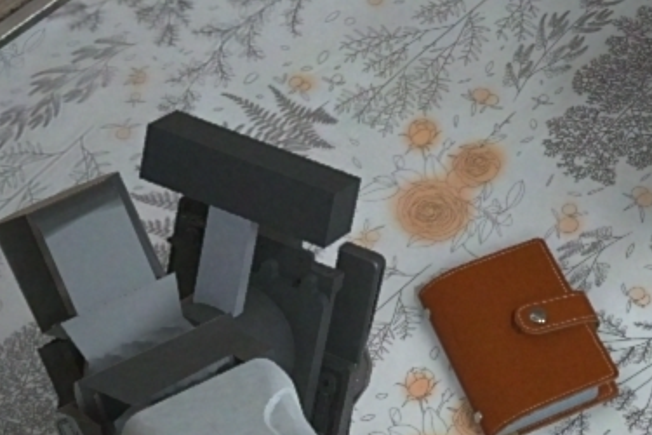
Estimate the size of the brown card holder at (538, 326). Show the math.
Actual size ≈ 8.2 cm
Edges: (454, 371), (591, 305)
Size in pixels = √((591 − 454)² + (371 − 305)²) = 152 px
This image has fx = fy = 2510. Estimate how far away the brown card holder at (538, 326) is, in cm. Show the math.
Distance from the camera = focal length × actual size / size in pixels = 2510 × 8.2 / 152 = 135.4 cm
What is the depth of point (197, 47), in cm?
149.1
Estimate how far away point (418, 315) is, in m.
1.380
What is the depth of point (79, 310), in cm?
98.9
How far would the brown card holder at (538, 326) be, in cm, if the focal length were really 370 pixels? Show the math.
Distance from the camera = focal length × actual size / size in pixels = 370 × 8.2 / 152 = 20.0 cm
